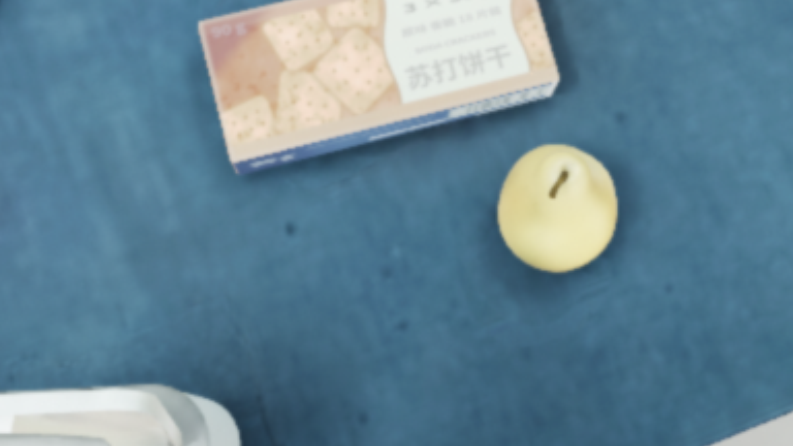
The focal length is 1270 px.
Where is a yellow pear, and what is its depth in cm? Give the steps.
Location: (552, 203)
Endpoints: (530, 264), (586, 152)
Apparent span = √((586 - 530)² + (264 - 152)²) = 125 px
Real span ≈ 7.3 cm
Distance = focal length × real span / apparent span = 1270 × 7.3 / 125 = 74.2 cm
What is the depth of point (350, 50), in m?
0.755
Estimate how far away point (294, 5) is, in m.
0.758
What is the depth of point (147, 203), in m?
0.762
